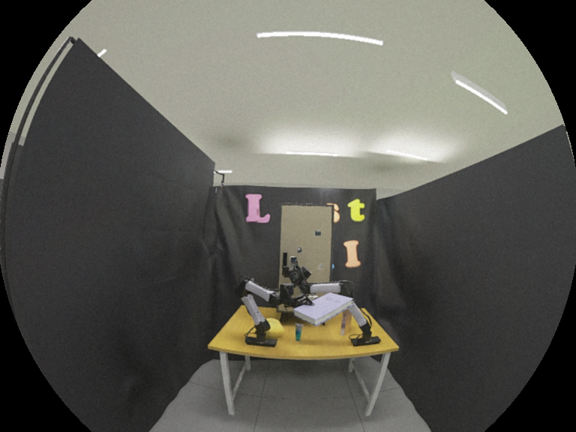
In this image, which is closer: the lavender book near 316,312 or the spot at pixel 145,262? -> lavender book near 316,312
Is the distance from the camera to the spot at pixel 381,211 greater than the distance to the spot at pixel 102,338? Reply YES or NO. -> YES
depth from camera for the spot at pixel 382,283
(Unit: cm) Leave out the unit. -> 190
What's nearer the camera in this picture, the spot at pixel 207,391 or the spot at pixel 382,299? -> spot at pixel 207,391
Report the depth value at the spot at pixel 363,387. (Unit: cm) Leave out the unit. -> 117
